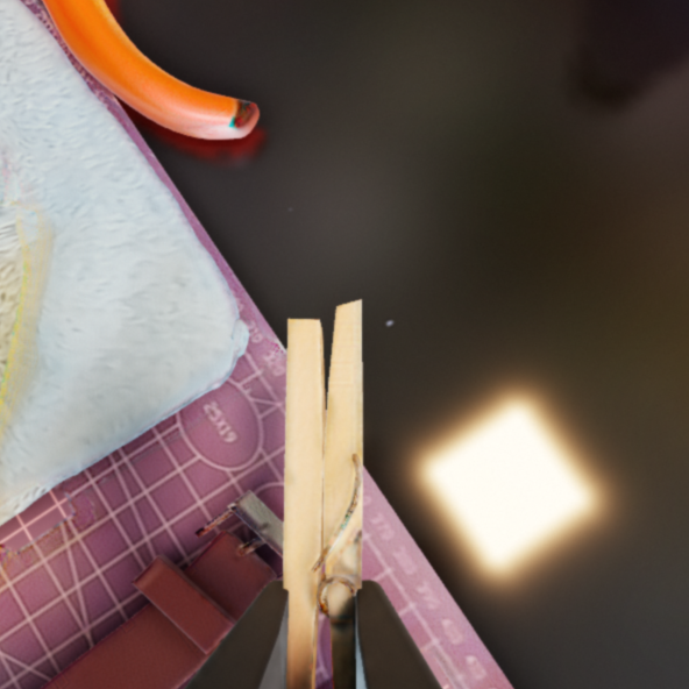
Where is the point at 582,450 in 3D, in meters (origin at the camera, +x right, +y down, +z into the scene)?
(0.062, 0.028, 0.183)

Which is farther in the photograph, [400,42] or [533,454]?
[400,42]

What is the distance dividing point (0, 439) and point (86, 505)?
2.7cm

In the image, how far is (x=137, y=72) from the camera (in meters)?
0.188

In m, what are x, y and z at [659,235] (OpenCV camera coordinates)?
(0.086, -0.030, 0.193)

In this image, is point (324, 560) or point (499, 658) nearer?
point (324, 560)

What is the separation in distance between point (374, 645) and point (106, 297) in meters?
0.133

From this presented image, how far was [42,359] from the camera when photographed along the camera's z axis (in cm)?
17.9

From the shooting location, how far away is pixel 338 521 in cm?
9.4

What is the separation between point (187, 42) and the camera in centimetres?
20.6

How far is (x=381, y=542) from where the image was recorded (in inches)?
6.97

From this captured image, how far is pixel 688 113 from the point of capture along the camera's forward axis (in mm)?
200

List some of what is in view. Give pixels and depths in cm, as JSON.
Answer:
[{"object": "wooden clothespin", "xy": [313, 501], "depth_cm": 9.5}, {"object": "orange-handled clippers", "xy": [130, 76], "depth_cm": 18.8}]

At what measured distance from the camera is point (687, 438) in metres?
0.184

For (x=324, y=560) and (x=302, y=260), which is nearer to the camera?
(x=324, y=560)

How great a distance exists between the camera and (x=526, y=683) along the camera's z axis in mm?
174

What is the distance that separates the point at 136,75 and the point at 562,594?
174mm
